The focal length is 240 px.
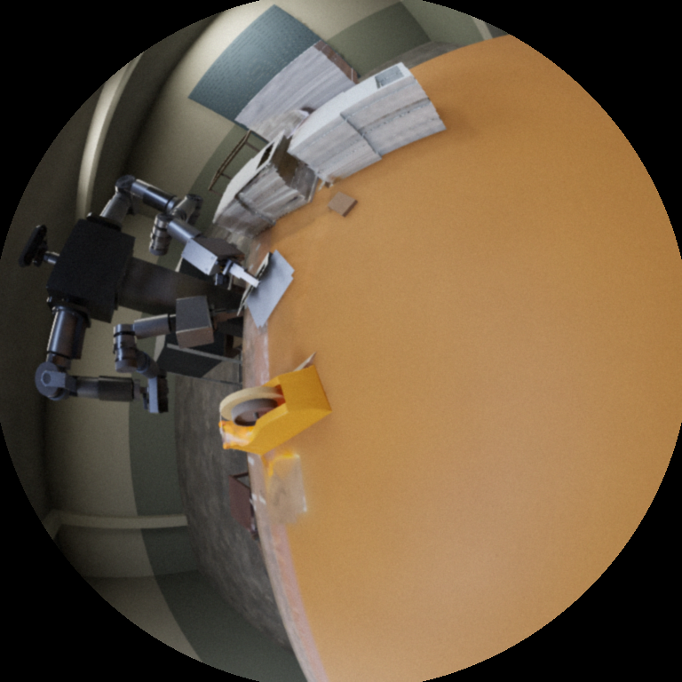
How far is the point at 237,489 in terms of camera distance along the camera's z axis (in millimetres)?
1330

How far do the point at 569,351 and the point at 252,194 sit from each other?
0.659m

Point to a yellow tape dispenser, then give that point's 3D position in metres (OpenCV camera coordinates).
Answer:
(308, 396), at (-0.046, 0.080, 0.338)

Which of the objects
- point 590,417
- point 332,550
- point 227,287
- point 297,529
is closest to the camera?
point 590,417

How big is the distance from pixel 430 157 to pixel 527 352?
350 millimetres

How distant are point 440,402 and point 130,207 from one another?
124.0cm

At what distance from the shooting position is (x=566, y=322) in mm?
169

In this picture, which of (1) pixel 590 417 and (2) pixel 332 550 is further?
(2) pixel 332 550

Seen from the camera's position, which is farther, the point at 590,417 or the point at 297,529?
the point at 297,529

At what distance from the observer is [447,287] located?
0.266 metres

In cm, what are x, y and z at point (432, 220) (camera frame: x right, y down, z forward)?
(12.9, -16.9, 29.3)

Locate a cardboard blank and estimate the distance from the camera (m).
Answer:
(271,270), 0.539 m

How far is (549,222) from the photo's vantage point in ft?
0.609

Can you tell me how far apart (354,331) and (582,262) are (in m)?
0.315

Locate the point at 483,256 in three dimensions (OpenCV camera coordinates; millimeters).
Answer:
(169, -101, 241)

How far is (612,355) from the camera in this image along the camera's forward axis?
0.127 meters

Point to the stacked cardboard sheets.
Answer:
(238, 184)

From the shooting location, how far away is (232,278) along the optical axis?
1979 mm

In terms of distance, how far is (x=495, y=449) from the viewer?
7.64 inches

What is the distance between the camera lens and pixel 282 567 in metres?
0.333
